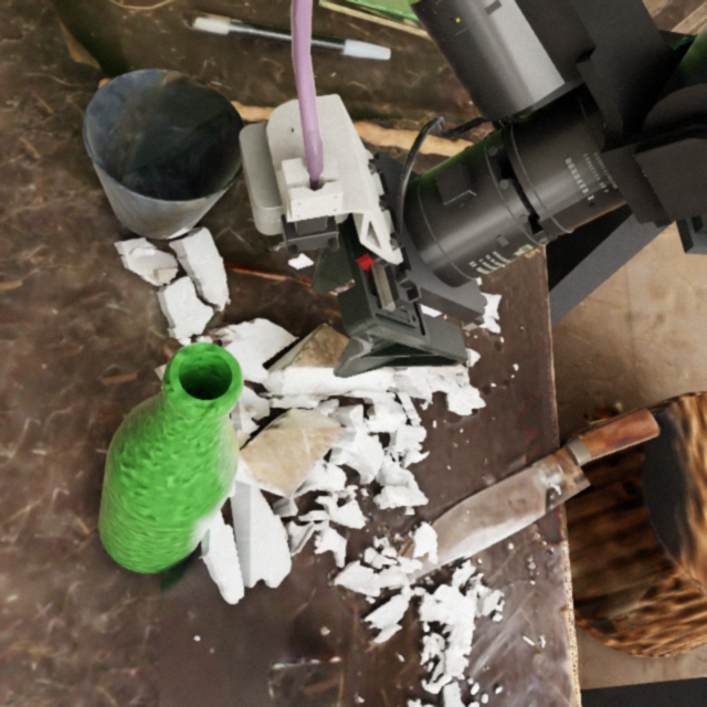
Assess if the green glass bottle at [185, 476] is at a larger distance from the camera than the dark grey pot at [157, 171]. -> No.
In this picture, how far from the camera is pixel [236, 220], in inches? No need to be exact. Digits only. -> 23
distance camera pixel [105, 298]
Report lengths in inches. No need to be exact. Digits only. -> 21
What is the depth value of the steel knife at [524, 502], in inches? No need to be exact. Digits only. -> 22
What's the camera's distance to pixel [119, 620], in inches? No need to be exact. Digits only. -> 18
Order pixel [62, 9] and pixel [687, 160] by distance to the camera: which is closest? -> pixel [687, 160]
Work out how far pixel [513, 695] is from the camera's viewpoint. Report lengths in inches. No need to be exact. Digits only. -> 20
